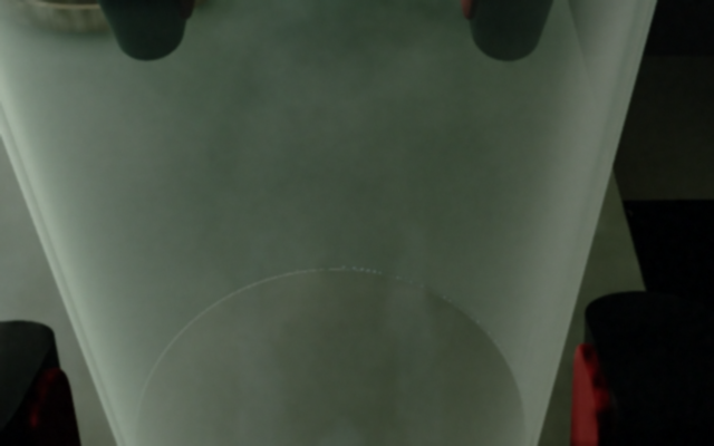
Identify whichever of the spot at pixel [22, 321] and the spot at pixel [681, 1] lies farther from the camera.
=> The spot at pixel [681, 1].
Identify whichever of the spot at pixel [624, 439] and the spot at pixel [634, 151] lies farther from the camera.
=> The spot at pixel [634, 151].
Identify whichever of the spot at pixel [662, 260] and the spot at pixel [693, 81] lies farther from the camera.
=> The spot at pixel [693, 81].
depth of the spot at pixel [15, 210]
[meters]
=> 0.399 meters.
